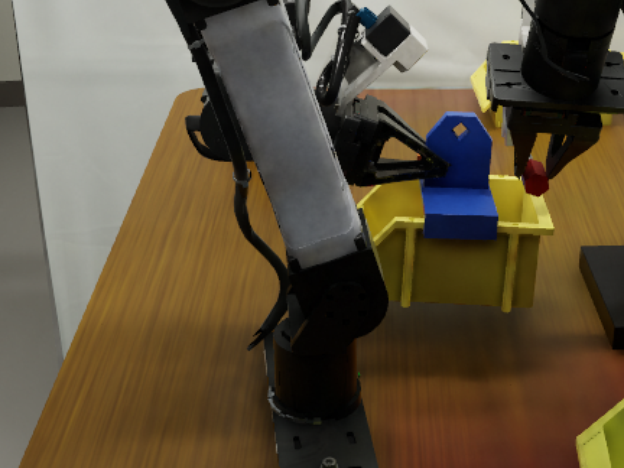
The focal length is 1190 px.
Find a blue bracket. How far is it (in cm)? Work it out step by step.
Position in the image: (452, 207)
Endpoints: (451, 111), (461, 239)
Size in the image = sqrt((461 - 451)**2 + (239 - 111)**2) = 128 px
Actual size ~ 10.9 cm
Depth = focal length * actual size / size in the image = 1190 * 10.9 / 128 = 101.3 cm
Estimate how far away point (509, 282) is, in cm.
100.1
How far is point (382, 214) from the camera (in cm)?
109.4
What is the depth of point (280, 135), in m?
0.800
